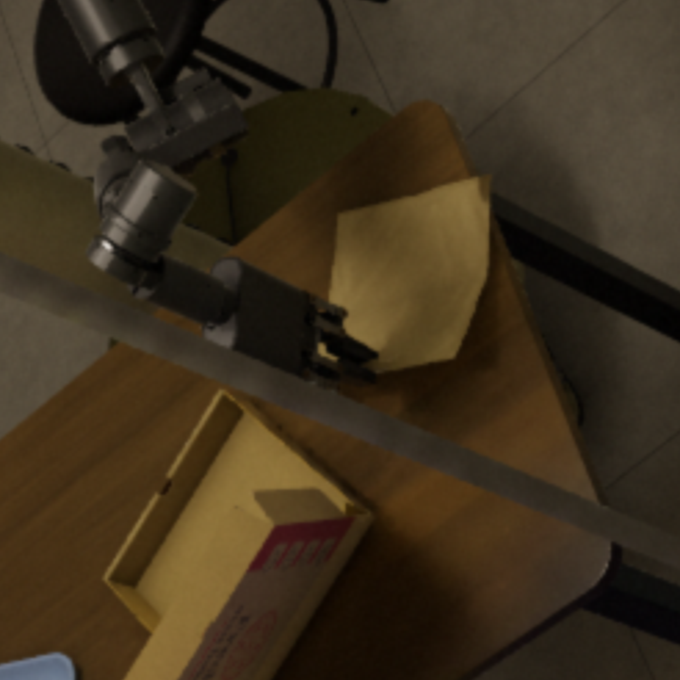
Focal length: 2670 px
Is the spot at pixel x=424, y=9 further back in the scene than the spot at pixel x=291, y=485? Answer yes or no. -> yes
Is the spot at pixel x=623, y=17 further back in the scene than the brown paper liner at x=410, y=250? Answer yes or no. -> yes
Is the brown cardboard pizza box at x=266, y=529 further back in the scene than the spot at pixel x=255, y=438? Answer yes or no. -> no
